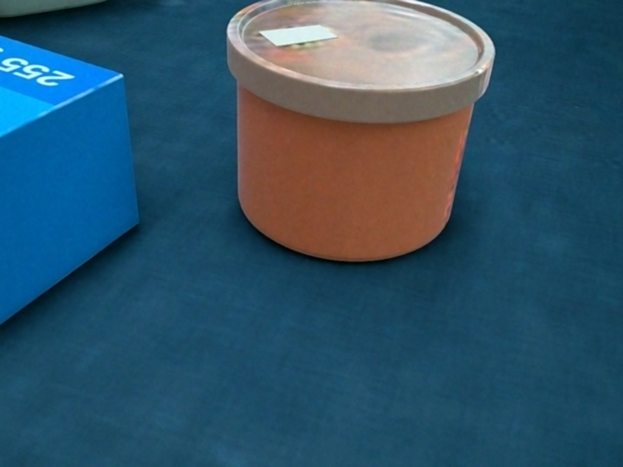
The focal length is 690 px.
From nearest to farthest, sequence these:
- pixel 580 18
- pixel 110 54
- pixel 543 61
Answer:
pixel 110 54, pixel 543 61, pixel 580 18

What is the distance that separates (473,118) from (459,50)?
10.1 centimetres

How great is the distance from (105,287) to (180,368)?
0.041 meters

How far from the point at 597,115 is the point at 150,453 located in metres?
0.255

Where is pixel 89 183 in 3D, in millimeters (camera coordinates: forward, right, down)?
(200, -65, -15)

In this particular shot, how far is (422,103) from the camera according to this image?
0.184 m

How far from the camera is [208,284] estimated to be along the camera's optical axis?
208 millimetres

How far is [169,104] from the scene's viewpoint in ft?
0.990

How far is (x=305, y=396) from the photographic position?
0.175 m

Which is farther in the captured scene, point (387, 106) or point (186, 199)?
point (186, 199)

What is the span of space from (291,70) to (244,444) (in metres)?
0.097

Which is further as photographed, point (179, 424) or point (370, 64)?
point (370, 64)

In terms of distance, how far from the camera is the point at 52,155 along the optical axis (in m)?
0.183

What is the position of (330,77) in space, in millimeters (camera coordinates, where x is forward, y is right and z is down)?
(189, 5, -43)

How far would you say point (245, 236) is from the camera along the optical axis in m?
0.228

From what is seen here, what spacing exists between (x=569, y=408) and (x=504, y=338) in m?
0.027

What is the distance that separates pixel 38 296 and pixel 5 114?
2.12 inches

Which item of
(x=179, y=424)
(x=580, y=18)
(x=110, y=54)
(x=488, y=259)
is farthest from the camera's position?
(x=580, y=18)

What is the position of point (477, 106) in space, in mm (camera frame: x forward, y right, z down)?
(318, 77, -59)

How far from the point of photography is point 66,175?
0.625ft

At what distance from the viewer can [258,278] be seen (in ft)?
0.693

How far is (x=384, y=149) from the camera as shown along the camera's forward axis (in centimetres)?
19.4

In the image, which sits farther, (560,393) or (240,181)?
(240,181)
